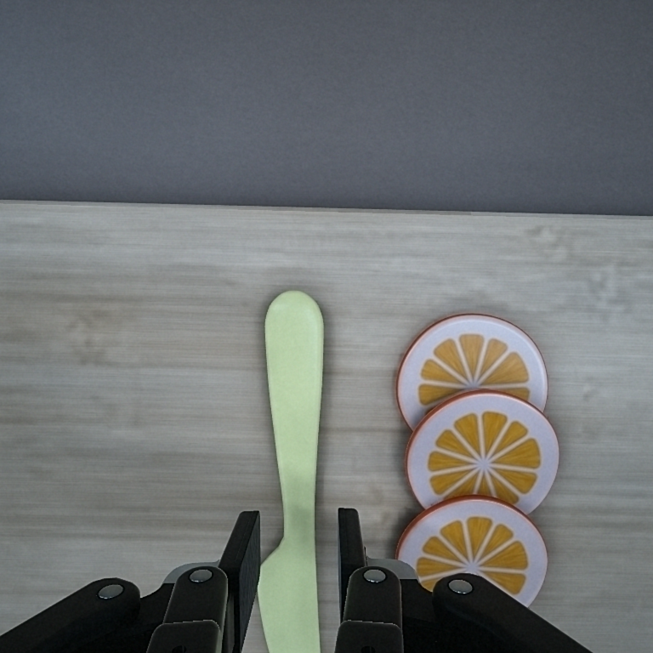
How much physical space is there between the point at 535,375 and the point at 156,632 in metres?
0.149

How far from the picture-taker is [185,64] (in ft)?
0.660

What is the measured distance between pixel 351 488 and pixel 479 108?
0.527 feet

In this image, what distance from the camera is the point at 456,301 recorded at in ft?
0.614

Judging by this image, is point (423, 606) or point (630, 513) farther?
point (630, 513)

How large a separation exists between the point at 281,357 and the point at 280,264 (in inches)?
1.38

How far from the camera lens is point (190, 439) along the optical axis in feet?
0.622

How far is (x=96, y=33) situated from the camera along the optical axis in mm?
201

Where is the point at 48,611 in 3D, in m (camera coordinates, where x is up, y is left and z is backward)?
(-0.058, 0.057, -0.101)

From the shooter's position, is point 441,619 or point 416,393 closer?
point 441,619

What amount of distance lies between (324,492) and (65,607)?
103mm

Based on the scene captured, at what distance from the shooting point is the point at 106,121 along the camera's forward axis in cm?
20.2

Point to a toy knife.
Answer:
(293, 588)

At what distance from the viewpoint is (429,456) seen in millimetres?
181

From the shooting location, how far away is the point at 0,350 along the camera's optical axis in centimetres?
18.8

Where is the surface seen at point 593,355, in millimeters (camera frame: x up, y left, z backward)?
(-11, -101, -188)

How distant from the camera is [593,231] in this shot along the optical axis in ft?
0.611

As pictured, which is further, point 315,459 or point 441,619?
point 315,459
